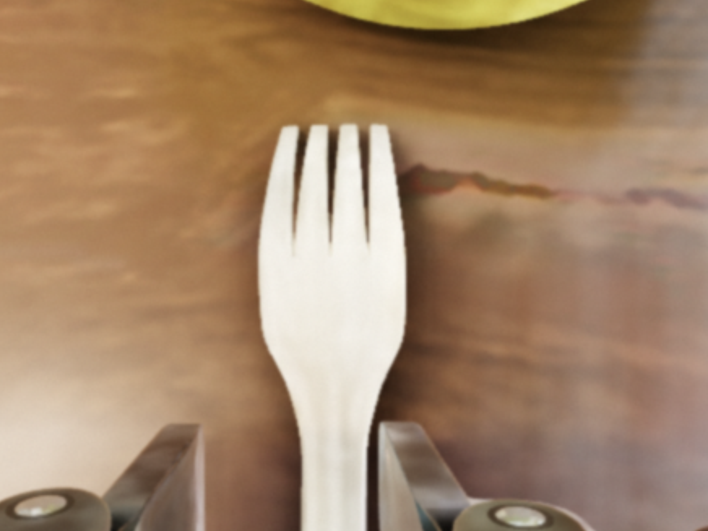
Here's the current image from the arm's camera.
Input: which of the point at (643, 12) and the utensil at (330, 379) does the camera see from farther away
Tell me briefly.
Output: The point at (643, 12) is deeper.
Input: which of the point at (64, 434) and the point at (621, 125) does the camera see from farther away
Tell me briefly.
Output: The point at (621, 125) is deeper.
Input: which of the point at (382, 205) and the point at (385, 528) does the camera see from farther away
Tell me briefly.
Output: The point at (382, 205) is deeper.
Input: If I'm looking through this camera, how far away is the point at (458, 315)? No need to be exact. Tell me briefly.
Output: 12 centimeters, roughly.
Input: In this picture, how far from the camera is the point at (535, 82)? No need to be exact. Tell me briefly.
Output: Close to 13 centimeters.
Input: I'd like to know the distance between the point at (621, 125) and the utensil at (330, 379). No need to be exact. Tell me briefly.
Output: My estimate is 8 centimeters.
